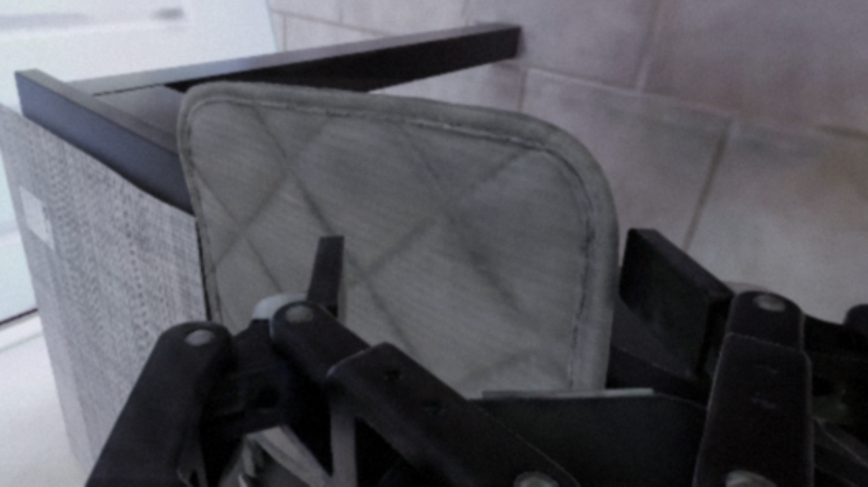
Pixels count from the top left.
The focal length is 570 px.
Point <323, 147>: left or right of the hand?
left

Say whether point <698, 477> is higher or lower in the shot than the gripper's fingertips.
lower

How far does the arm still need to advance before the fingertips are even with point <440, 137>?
2.2 cm

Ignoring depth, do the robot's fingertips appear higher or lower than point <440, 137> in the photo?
lower

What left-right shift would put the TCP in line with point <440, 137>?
left by 0.9 cm

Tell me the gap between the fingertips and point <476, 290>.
2.3 cm

